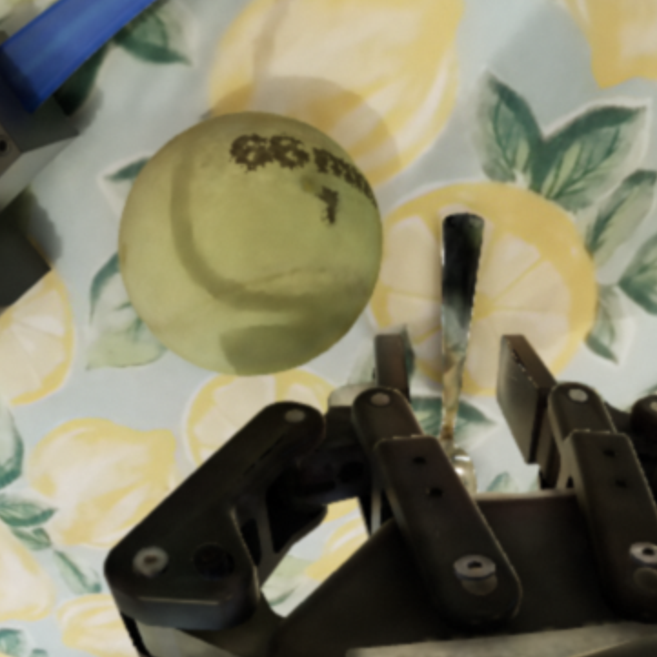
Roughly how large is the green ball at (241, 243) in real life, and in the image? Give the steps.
Physical size ≈ 6.3 cm
Edges: (115, 243), (385, 243)
Size in the image = 385 - 115 = 270 px
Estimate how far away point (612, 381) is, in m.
0.210
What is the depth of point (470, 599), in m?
0.073
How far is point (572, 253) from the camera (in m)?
0.186
